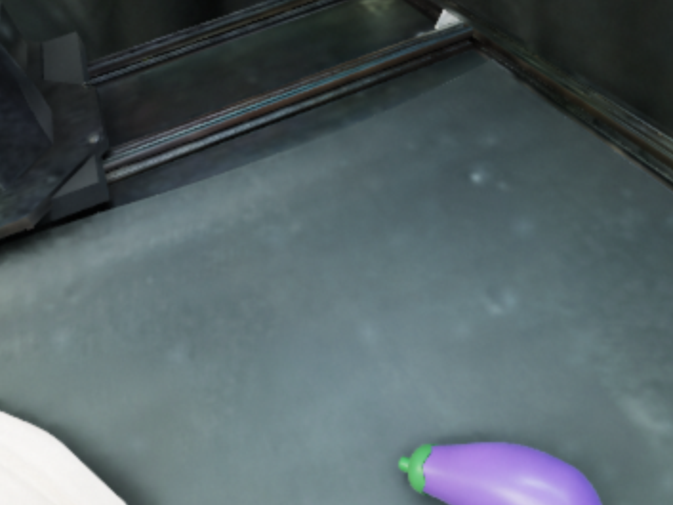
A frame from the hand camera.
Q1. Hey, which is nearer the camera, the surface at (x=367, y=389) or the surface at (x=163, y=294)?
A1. The surface at (x=367, y=389)

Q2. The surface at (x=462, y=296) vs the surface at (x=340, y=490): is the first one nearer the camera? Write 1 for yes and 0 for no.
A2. 0

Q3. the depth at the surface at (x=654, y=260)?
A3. Approximately 11.7 inches

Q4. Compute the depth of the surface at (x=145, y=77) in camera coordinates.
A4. Approximately 19.5 inches

